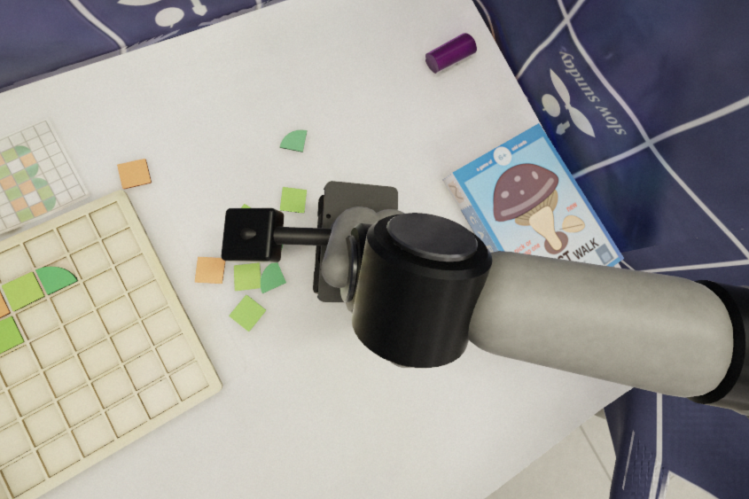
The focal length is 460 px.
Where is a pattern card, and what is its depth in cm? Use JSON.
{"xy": [27, 157], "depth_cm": 45.5}
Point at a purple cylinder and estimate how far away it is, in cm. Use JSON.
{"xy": [464, 48], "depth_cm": 55.2}
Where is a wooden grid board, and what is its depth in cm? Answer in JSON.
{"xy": [135, 363], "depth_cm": 43.6}
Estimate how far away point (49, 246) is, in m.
0.440
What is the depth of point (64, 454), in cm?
41.1
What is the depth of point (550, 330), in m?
0.217
